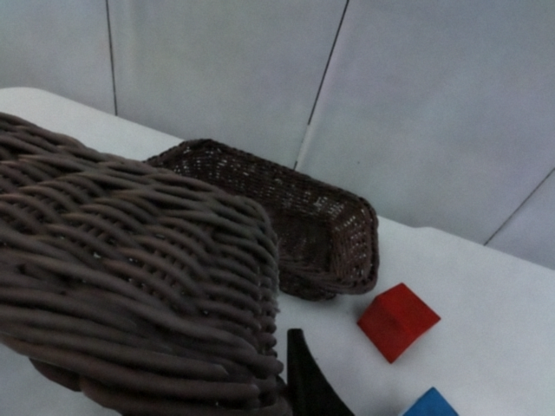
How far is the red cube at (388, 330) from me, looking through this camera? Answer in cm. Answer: Around 26.4 cm
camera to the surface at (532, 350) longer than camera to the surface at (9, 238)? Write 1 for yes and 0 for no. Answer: 1
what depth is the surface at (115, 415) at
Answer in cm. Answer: Around 18.6 cm
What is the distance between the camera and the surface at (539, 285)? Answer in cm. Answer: Around 45.7 cm
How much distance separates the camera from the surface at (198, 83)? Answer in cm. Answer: Around 50.4 cm
